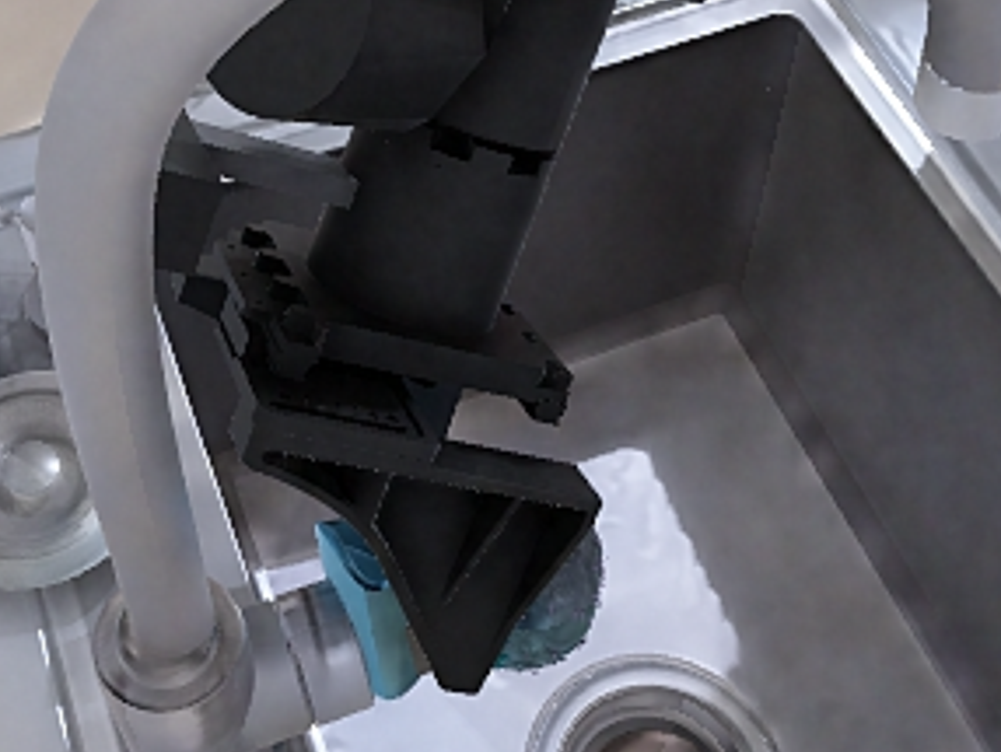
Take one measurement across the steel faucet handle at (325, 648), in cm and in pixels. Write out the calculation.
True size ≈ 4.0 cm
Opposite edges: (304, 584), (347, 716)
Apparent size = sqrt((347 - 304)^2 + (716 - 584)^2) = 139 px
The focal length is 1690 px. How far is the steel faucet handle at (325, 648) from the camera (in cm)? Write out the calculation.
Distance = focal length * true size / apparent size = 1690 * 4.0 / 139 = 48.6 cm
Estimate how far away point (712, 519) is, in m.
0.832
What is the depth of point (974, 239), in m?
0.672
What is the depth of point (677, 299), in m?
0.897
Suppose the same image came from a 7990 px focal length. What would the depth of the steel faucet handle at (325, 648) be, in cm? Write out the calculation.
Distance = focal length * true size / apparent size = 7990 * 4.0 / 139 = 229.9 cm
